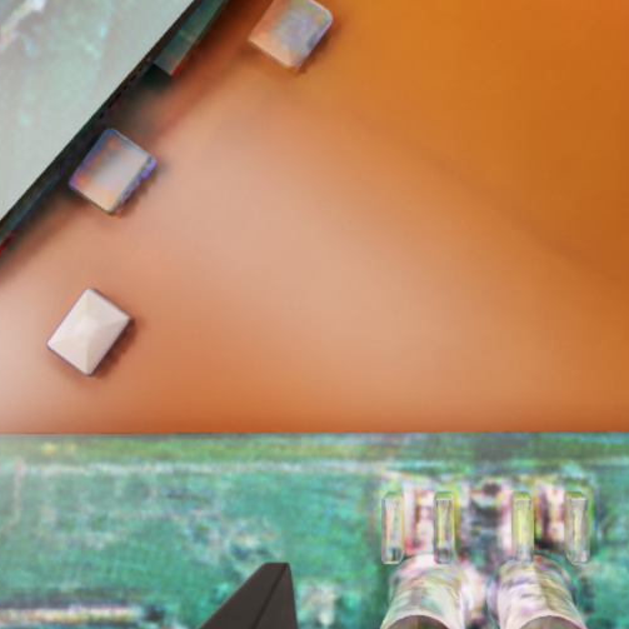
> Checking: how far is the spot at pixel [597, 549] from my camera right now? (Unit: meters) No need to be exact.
0.13 m
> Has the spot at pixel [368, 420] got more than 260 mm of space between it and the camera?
no
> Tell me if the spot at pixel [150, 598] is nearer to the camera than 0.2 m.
yes
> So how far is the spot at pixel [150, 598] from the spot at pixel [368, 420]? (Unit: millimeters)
42 mm
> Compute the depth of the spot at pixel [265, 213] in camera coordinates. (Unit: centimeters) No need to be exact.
15 cm
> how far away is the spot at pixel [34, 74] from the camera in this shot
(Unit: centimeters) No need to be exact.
15 cm
